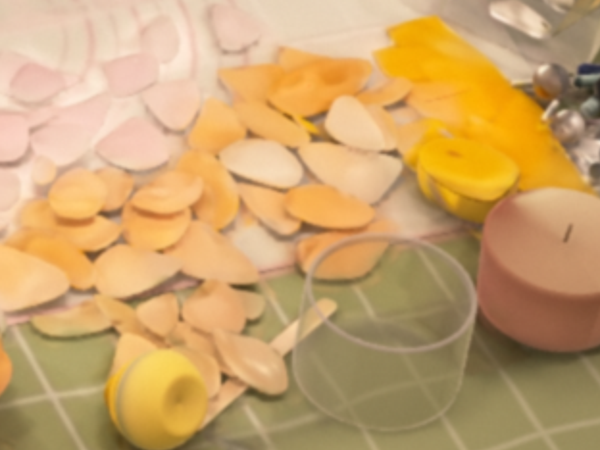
1. Would you say the pink candle at x=583, y=270 lies more than 2.5 ft from where the camera is?
Yep
2. Distance from the pink candle at x=583, y=270 to the glass jar at x=375, y=349, in feet?
0.4
3. Does the glass jar at x=375, y=349 lie beyond 8 ft of the camera?
Nope
4. Give the depth of the point at x=162, y=320 relative to the camera. Use feet.
5.9
5. If I'm looking through this camera, how far away is the point at x=222, y=241, in feet?
6.1
6. distance the point at x=360, y=66 and the point at x=554, y=345
Use feet.
0.7
